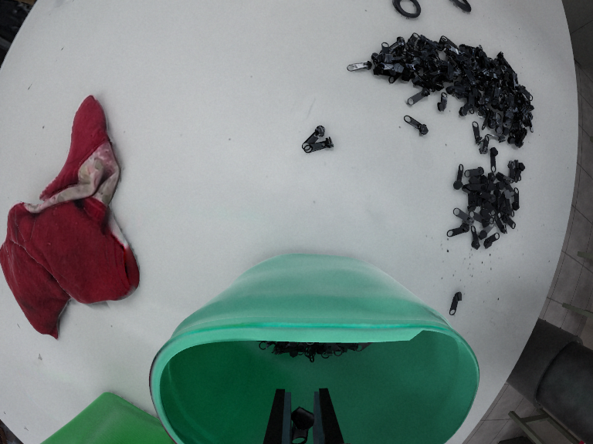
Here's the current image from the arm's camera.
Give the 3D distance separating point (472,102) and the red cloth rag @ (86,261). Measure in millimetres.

About 516 mm

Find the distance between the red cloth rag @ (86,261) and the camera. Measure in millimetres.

About 260 mm

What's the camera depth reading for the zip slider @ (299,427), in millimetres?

About 101 mm

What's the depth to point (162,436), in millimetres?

About 276 mm

